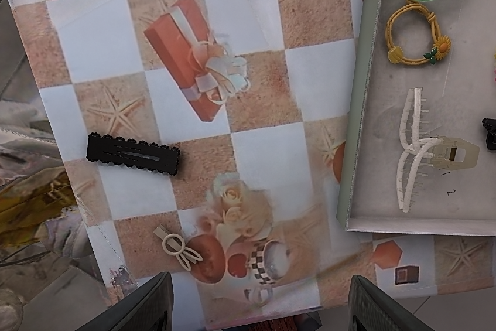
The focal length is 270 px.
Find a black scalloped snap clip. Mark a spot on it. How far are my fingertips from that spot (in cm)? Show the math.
Where the fingertips would meet: pixel (259, 290), depth ≈ 9.2 cm
Black scalloped snap clip: pixel (94, 154), depth ≈ 24.4 cm
Ahead = object depth - fingertip depth = 24.4 - 9.2 = 15.2 cm
Right of the fingertips ≈ -15.3 cm
Down from the fingertips ≈ -5.4 cm
Straight-line distance = √(ahead² + right² + down²) = √(15.2² + (-15.3)² + (-5.4)²) = 22.2 cm
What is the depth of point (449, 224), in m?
0.27
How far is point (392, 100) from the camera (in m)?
0.25
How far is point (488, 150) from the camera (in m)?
0.26
